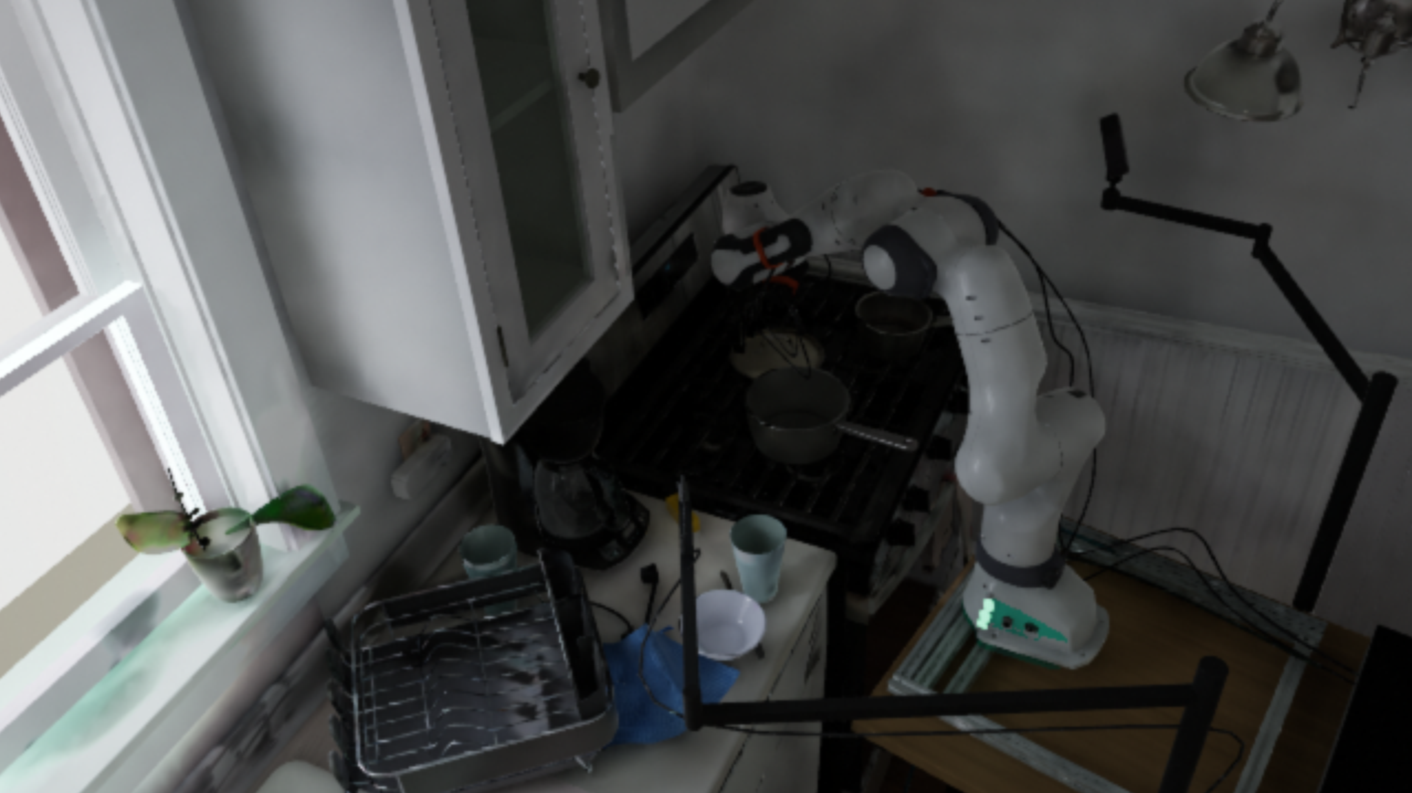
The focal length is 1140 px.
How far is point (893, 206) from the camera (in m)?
1.685
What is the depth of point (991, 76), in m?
2.266
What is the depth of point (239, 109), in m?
1.384
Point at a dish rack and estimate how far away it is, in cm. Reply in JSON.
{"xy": [538, 661], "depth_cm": 178.8}
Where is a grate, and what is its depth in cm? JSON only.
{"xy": [858, 533], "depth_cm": 193.0}
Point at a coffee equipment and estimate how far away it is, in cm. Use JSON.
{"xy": [573, 506], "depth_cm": 191.8}
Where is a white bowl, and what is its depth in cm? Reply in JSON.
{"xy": [725, 626], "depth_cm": 182.5}
